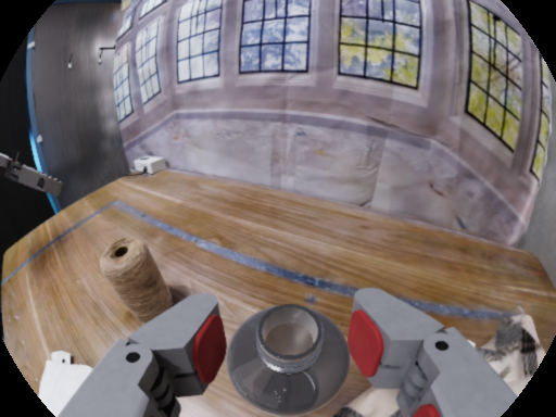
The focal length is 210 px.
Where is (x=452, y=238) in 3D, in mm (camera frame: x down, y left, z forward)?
(69, -400, 364)

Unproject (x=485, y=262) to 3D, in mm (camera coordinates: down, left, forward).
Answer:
(116, -449, 284)

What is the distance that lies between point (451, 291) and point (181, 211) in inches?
22.72

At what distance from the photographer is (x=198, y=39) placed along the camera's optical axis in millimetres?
420

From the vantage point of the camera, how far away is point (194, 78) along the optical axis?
486mm

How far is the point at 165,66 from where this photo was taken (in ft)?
1.65

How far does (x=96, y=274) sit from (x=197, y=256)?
211 millimetres

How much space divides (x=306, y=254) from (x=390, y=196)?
25.6 cm

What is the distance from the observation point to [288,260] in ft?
1.10

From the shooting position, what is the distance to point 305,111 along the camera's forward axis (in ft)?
1.40

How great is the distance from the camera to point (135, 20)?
0.48 metres

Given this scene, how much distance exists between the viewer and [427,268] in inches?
11.75

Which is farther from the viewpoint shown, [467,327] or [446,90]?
[446,90]

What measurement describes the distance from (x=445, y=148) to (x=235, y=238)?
1.542 feet

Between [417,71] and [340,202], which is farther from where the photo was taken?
[340,202]

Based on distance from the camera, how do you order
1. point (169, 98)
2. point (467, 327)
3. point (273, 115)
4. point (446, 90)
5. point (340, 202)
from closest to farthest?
point (467, 327)
point (446, 90)
point (273, 115)
point (340, 202)
point (169, 98)

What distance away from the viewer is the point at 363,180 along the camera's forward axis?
0.46 m
